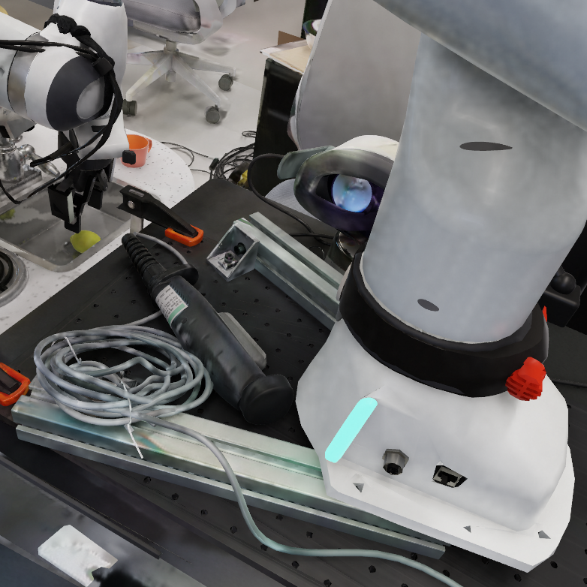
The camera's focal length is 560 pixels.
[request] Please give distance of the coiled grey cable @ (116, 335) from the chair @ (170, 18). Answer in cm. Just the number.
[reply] 193.6
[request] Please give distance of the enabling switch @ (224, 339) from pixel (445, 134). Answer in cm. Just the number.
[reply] 26.6
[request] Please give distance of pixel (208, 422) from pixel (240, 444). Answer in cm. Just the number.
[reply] 3.0
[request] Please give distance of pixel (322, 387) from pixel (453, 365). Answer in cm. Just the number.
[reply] 11.4
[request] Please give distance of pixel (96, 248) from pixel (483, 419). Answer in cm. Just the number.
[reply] 65.9
